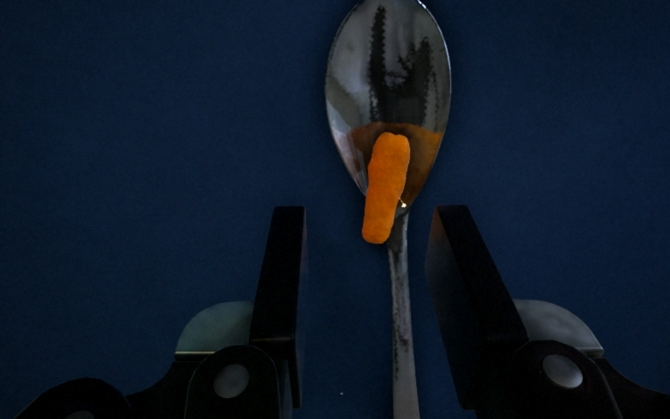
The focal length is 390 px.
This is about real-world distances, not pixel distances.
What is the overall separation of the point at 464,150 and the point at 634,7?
56 millimetres

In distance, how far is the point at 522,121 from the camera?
113mm

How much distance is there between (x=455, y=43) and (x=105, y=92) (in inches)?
3.98

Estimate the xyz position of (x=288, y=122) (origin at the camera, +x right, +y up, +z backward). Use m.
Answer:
(-0.014, 0.026, -0.115)

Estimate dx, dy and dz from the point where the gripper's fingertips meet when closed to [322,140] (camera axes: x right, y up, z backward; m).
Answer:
(-0.012, 0.027, -0.021)

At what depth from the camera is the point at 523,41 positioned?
0.107m

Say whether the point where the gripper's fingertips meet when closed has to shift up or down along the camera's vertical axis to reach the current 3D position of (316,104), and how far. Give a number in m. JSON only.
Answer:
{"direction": "up", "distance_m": 0.037}

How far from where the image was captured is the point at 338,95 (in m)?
0.106

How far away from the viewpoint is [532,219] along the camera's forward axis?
0.123m

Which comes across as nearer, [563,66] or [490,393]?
[490,393]

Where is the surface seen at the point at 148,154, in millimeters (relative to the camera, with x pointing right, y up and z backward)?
(-57, 17, -120)

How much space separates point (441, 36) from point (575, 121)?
0.050 m

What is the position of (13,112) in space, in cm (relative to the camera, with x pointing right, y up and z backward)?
(-9.6, 2.9, -11.7)

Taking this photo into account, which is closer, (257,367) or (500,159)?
(257,367)

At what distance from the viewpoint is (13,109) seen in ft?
0.382

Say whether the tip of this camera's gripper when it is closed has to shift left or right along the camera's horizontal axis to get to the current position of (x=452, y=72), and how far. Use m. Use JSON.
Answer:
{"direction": "right", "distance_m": 0.025}

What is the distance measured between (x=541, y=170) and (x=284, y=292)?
9.1cm

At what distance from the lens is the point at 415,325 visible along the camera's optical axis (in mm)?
136

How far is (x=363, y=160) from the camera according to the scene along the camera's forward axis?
0.116 metres

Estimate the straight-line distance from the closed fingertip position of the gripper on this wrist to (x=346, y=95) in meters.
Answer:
0.040

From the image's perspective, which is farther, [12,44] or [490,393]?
[12,44]

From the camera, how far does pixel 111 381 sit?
0.485ft

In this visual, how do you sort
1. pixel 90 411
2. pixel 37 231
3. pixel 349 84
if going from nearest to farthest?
pixel 90 411, pixel 349 84, pixel 37 231

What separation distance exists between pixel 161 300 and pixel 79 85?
7.3 cm

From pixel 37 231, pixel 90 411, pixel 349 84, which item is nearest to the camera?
pixel 90 411

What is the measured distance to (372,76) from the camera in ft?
0.351

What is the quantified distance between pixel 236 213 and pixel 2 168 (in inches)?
2.92
